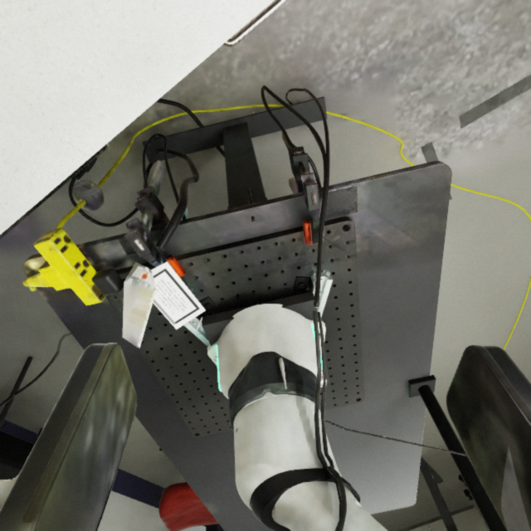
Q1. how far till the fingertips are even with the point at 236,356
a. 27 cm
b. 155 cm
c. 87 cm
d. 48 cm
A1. a.

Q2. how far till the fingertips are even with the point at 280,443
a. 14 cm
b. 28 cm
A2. a.

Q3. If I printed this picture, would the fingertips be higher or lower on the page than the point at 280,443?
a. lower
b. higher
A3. b.

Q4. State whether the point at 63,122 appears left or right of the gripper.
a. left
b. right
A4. a.

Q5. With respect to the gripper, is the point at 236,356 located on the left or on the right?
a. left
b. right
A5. a.

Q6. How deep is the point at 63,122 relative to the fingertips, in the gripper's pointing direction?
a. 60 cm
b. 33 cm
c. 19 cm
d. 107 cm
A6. b.

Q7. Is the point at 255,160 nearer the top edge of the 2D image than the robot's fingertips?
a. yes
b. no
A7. a.

